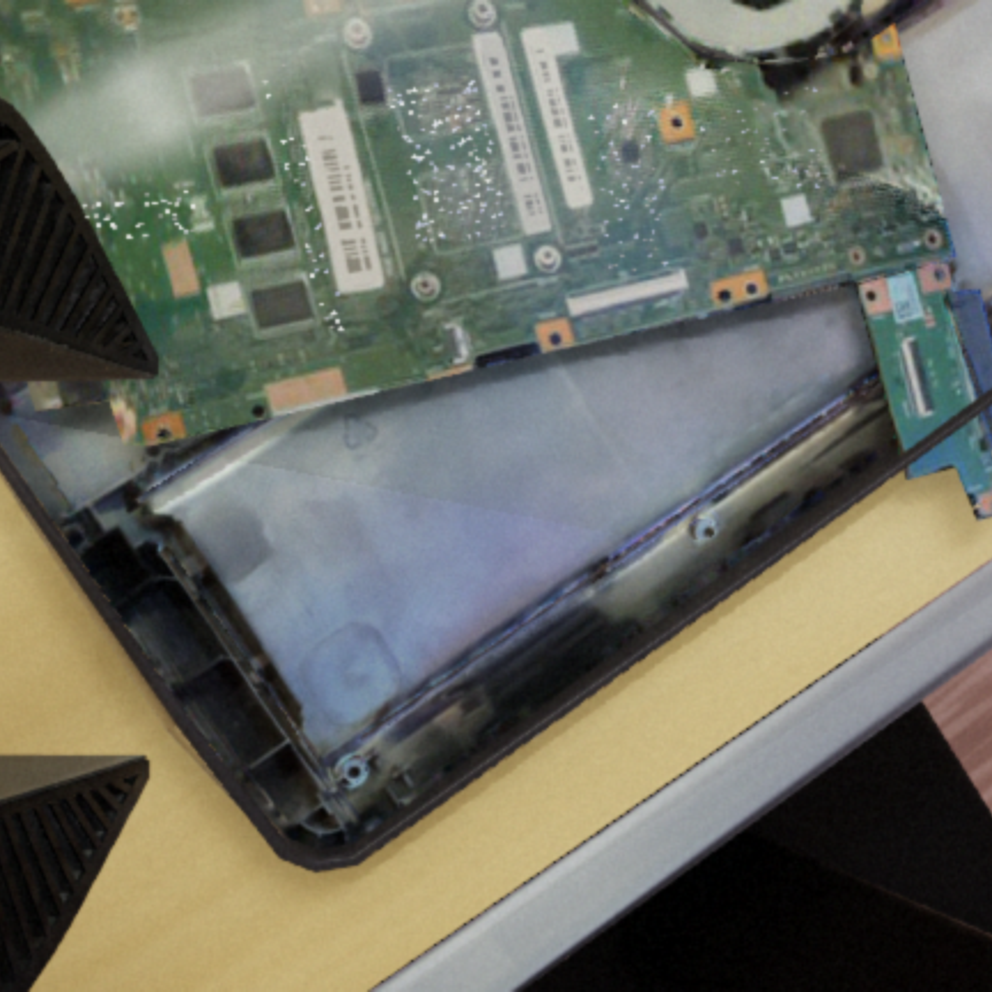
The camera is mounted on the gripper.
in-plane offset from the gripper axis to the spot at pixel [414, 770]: Right by 1.8 cm and down by 4.4 cm.
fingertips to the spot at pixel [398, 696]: 12.5 cm.
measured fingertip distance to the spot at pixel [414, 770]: 13.1 cm.
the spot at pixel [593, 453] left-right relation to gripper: Right.
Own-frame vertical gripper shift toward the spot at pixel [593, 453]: Up.
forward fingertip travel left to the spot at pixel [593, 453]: 14.2 cm.
